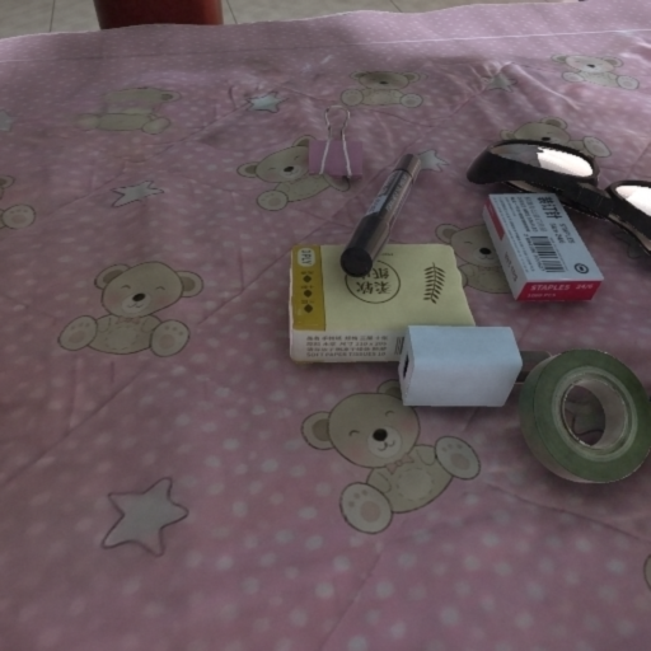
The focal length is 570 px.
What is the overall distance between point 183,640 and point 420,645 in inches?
2.81

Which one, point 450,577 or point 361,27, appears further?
point 361,27

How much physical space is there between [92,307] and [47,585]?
0.123 m

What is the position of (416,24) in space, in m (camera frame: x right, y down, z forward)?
(0.082, -0.272, 0.512)

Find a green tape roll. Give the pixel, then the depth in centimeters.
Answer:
(566, 460), 19.9 centimeters

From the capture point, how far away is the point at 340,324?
0.228 m

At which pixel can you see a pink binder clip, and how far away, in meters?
(331,160), 0.335 meters

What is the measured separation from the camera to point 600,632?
0.178 metres

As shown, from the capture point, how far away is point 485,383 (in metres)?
0.217

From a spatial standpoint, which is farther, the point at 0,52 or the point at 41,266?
the point at 0,52

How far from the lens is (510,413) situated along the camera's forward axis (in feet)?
0.766

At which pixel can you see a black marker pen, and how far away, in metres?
(396, 200), 0.276 metres

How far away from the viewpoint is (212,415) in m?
0.225

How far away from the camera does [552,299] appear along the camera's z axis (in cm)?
27.2

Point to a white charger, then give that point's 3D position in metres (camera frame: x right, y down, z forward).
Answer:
(472, 352), at (0.055, 0.010, 0.212)

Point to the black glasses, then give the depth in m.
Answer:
(520,174), 0.308 m

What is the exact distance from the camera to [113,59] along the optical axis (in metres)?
0.438

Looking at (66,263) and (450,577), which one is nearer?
(450,577)

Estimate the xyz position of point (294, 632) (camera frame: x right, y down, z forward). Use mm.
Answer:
(-10, 94, 174)

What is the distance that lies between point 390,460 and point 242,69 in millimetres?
336

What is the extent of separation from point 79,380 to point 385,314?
0.129 metres

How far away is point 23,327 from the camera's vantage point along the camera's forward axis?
252 mm
